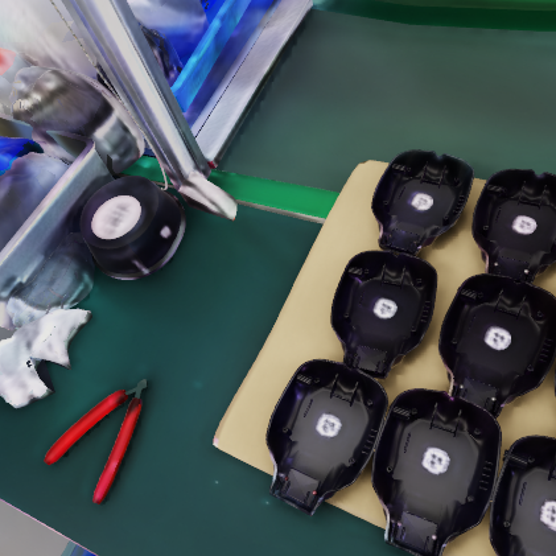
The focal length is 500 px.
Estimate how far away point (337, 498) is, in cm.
42.4
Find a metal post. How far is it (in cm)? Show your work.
Position in the image: (135, 77)
Edges: (120, 98), (162, 72)
Apparent size = √((162 - 120)² + (98 - 72)²) = 49 px
Physical size ≈ 5.0 cm
Depth = focal length × physical size / apparent size = 500 × 5.0 / 49 = 51.0 cm
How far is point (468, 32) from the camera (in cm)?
70.0
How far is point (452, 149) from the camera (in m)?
0.609
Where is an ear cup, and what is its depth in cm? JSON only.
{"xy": [497, 337], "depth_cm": 44.9}
